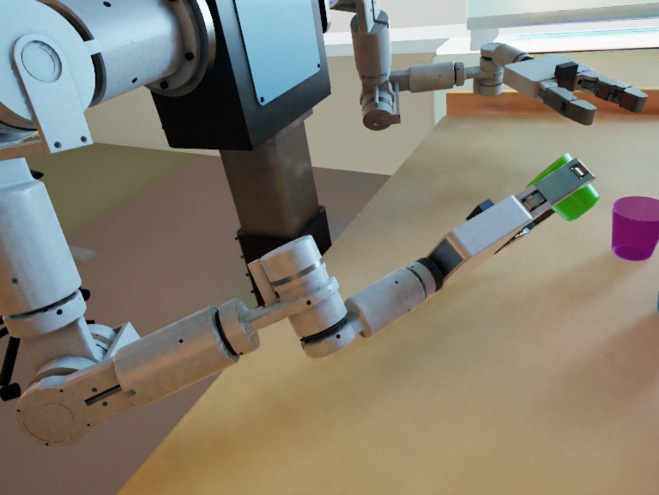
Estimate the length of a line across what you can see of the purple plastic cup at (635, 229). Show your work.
Actual span ≈ 10.5 cm
Edge pixels: (635, 195), (635, 261)
Span in pixels = 261 − 195 = 66 px
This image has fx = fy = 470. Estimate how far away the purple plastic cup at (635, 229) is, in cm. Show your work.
Distance from the camera = focal length × actual span ÷ span in pixels = 470 × 10.5 ÷ 66 = 74.8 cm
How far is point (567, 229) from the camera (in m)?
0.856
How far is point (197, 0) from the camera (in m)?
0.570
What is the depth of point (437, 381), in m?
0.613
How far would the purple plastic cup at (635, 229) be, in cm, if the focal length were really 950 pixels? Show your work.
Distance from the camera = focal length × actual span ÷ span in pixels = 950 × 10.5 ÷ 66 = 151.1 cm
